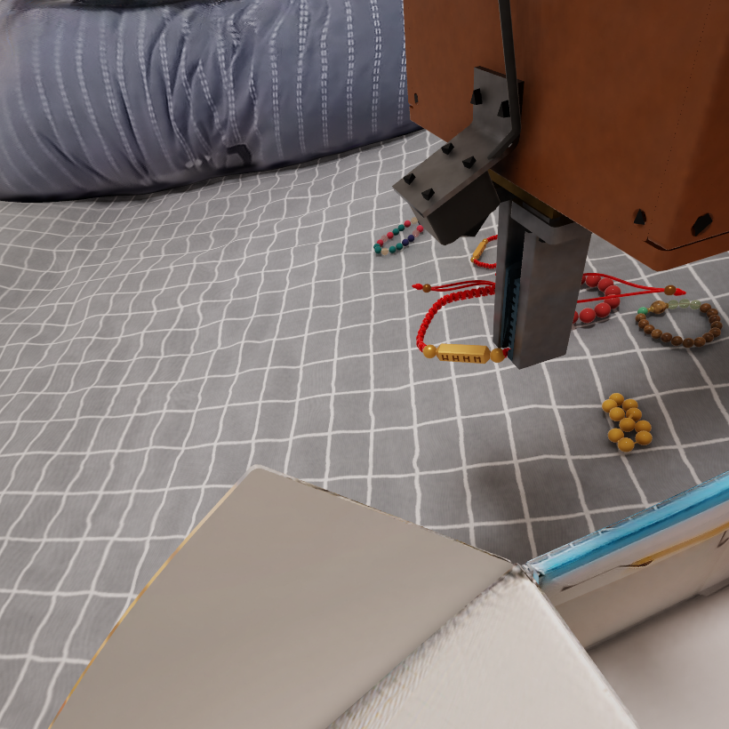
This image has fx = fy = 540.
proximity winner the red cord bracelet at (468, 355) vs the yellow bead bracelet at (624, 426) = red cord bracelet
the brown bead bracelet at (658, 309) depth value (inches) = 19
straight-line distance the point at (701, 124) to the brown bead bracelet at (658, 309) (inches) = 16
the blue striped folded quilt at (90, 131) z-depth (inches) = 36
lens-to-point at (484, 93) distance (inches) = 7
the point at (653, 706) / the blue striped folded quilt at (90, 131) distance (inches) = 42
the point at (73, 36) camera distance (inches) = 35
more distant of the point at (653, 706) / the point at (465, 622) = point at (653, 706)
